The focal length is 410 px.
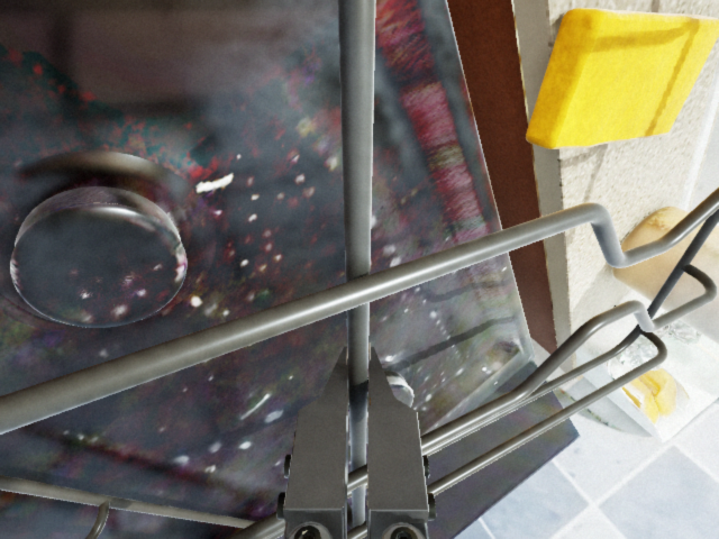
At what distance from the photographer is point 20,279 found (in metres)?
0.15

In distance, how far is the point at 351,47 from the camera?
0.06m

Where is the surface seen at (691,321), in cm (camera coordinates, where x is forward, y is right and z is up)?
(32.7, 26.6, -4.2)

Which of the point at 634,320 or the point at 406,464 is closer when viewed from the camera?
the point at 406,464

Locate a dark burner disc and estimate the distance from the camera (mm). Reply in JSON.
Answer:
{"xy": [109, 252], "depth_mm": 161}

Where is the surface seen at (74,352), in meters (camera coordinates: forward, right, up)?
(0.205, -0.143, -0.041)

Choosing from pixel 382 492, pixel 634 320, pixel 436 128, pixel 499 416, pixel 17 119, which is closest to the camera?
pixel 382 492

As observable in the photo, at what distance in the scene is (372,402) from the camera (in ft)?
0.36

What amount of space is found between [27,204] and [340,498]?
15.9cm

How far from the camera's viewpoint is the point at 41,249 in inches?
5.88

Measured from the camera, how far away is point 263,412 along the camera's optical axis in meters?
0.30

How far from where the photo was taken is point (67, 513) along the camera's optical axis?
26.7 cm

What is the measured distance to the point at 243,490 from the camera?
0.35m

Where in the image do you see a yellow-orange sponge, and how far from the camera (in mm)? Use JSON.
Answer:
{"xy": [624, 85], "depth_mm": 209}

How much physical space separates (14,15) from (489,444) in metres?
0.48

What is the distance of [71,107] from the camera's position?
0.15m

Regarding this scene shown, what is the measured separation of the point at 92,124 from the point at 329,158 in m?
0.10

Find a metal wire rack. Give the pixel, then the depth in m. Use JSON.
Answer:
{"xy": [353, 124], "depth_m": 0.070}

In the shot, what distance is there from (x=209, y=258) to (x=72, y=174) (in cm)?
7.0

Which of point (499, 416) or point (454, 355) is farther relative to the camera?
point (454, 355)
